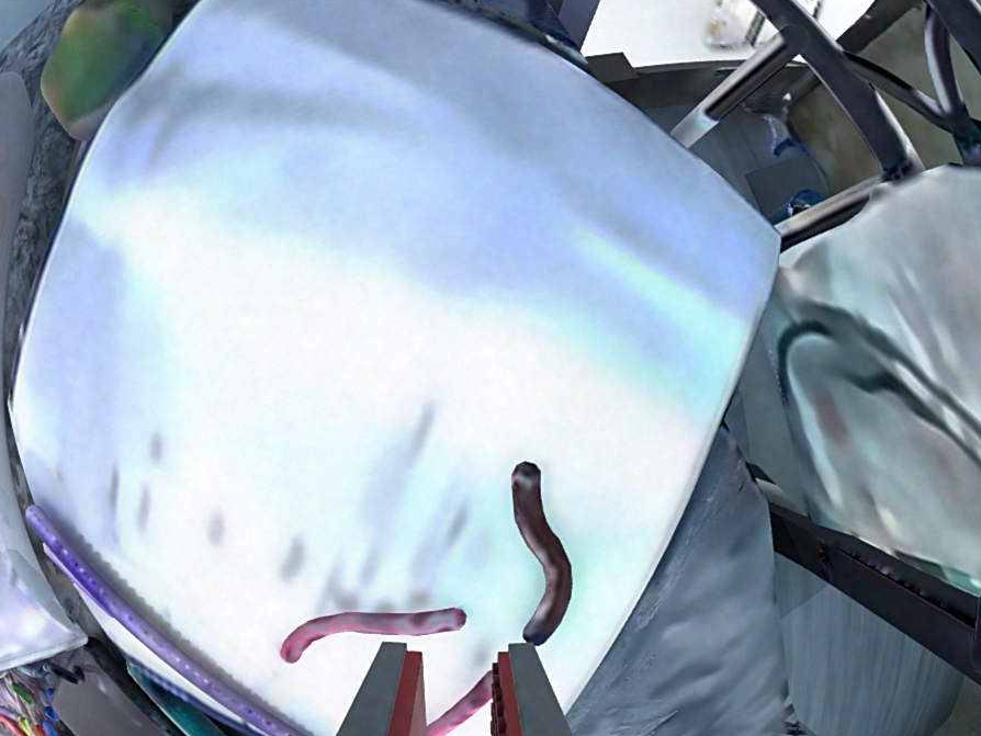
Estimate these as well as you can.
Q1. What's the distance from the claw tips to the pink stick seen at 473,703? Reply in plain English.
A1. About 4.4 centimetres straight-line.

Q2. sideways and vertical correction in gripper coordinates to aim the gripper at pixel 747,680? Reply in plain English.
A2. In the gripper frame, pointing the fingers straight at pixel 747,680 calls for a shift of 10.7 centimetres right and 5.1 centimetres down.

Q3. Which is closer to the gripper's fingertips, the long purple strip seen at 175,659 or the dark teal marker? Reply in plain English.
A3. It would be the long purple strip.

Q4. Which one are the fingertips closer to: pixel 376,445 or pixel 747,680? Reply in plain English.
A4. Pixel 376,445 is closer.

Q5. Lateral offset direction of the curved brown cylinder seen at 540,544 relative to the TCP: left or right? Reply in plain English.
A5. It's right for the curved brown cylinder seen at 540,544.

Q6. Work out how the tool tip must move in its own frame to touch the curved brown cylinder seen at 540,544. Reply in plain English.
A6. Using the gripper's own axes, the move from the fingertips to the curved brown cylinder seen at 540,544 is 1.9 centimetres right, 2.1 centimetres up and 3.1 centimetres forward.

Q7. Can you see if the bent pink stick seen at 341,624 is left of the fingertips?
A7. yep

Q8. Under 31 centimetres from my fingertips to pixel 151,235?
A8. yep

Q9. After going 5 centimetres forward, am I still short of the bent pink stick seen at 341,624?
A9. nope

